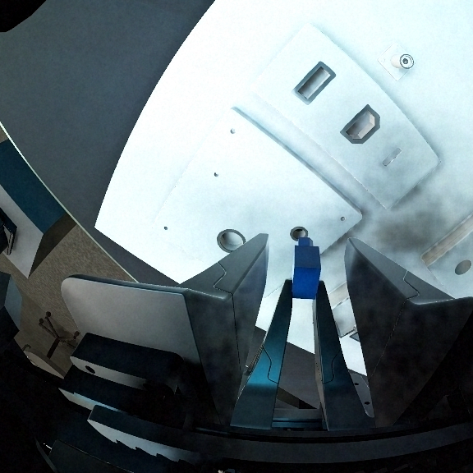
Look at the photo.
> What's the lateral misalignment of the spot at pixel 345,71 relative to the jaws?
0.021 metres to the right
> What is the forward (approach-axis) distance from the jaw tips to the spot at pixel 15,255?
0.094 metres
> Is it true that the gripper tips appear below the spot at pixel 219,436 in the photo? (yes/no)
no
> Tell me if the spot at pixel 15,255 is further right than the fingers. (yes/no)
no
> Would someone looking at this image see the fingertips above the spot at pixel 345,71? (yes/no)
no
